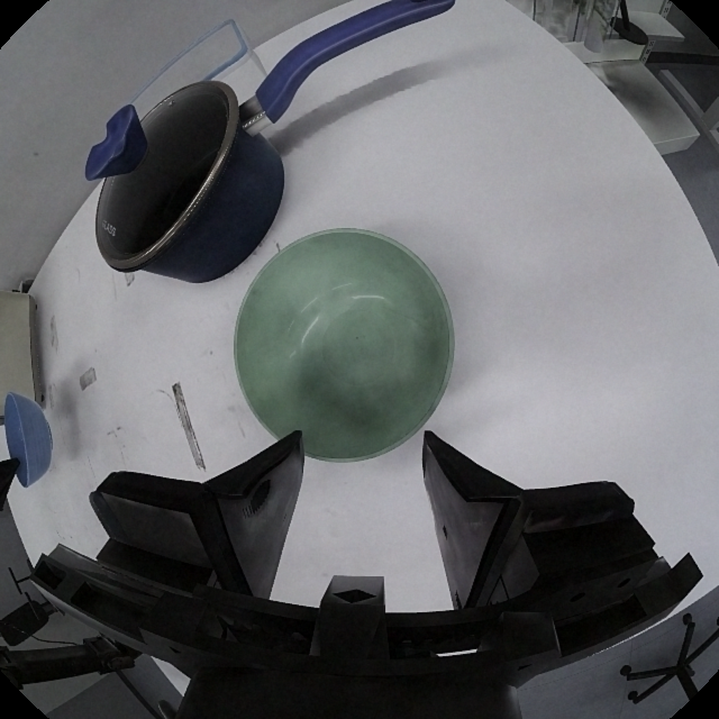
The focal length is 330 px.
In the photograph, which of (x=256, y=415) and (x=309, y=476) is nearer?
(x=256, y=415)

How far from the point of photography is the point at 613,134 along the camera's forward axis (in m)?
0.17

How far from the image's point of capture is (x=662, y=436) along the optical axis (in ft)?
0.55

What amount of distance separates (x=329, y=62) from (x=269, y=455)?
0.38 meters

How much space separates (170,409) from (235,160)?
24.0cm

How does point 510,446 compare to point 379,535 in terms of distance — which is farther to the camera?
point 379,535

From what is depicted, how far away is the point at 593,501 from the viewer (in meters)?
0.05

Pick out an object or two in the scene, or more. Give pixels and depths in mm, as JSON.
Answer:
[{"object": "glass pot lid", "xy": [139, 218], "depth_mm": 177}, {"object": "green bowl", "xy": [373, 374], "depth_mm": 225}, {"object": "blue bowl", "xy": [32, 428], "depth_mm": 257}, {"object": "dark blue saucepan", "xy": [237, 217], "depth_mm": 214}]

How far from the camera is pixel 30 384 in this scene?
0.38 meters

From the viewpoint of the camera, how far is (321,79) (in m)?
0.25

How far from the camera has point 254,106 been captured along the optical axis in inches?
7.14

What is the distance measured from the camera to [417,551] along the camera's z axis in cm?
22.0

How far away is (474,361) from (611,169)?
0.657ft

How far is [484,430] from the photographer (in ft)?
0.68

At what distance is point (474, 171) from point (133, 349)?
383 millimetres

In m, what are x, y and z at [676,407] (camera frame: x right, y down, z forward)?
(0.240, 0.036, 0.163)

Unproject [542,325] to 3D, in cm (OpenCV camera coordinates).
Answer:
(12.4, -2.3, 19.7)

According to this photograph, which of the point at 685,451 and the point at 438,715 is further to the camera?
the point at 685,451
